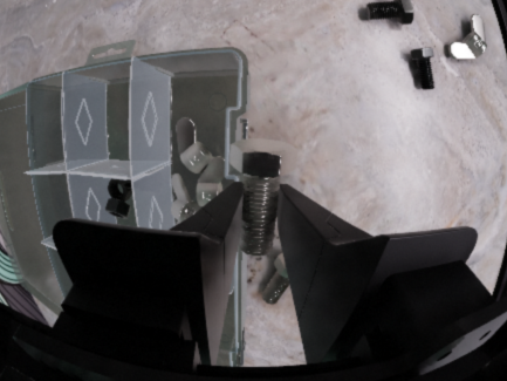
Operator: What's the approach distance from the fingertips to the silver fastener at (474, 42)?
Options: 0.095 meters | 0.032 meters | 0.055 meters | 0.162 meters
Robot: 0.055 meters
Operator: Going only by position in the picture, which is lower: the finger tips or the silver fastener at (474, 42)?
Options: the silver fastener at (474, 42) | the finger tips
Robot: the finger tips
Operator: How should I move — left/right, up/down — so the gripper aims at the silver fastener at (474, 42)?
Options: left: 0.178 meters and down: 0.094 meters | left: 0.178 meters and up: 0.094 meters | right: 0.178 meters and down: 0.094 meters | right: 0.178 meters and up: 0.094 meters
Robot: right: 0.178 meters and up: 0.094 meters
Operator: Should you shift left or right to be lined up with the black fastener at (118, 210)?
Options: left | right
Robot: left
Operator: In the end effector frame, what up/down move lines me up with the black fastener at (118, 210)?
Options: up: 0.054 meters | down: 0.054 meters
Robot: down: 0.054 meters
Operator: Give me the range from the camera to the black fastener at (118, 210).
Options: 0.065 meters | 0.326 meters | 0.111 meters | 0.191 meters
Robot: 0.191 meters
